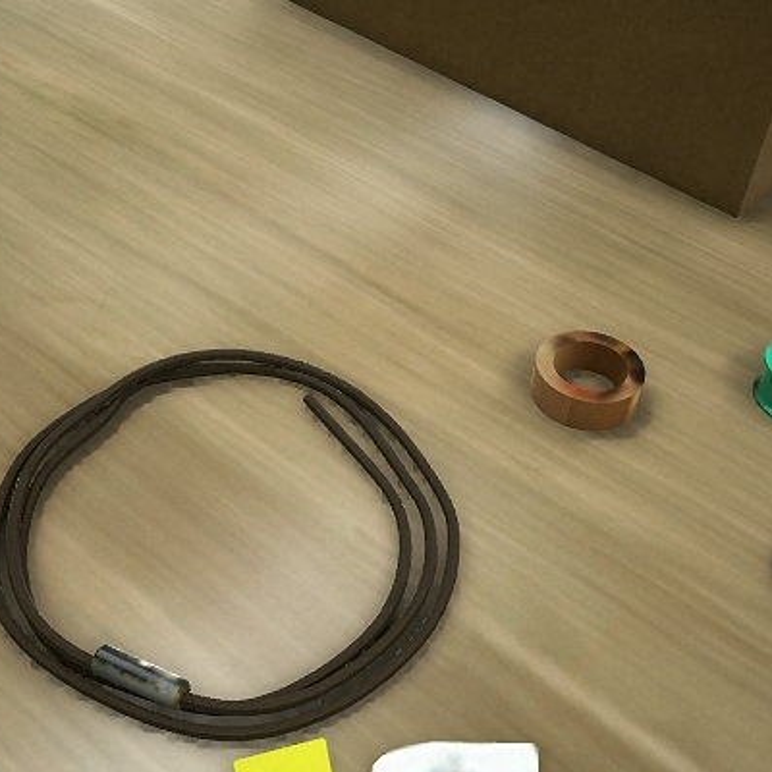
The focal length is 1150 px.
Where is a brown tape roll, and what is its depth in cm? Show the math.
Location: (581, 415)
Edges: (535, 368), (640, 394)
Apparent size = sqrt((640 - 535)^2 + (394 - 368)^2) = 108 px
Actual size: about 5.5 cm
Distance = focal length * actual size / apparent size = 1150 * 5.5 / 108 = 58.6 cm
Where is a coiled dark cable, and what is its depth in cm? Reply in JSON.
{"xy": [151, 686], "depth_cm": 45.1}
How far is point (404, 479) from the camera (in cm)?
55.3
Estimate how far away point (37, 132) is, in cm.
77.4
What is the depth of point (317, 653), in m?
0.484
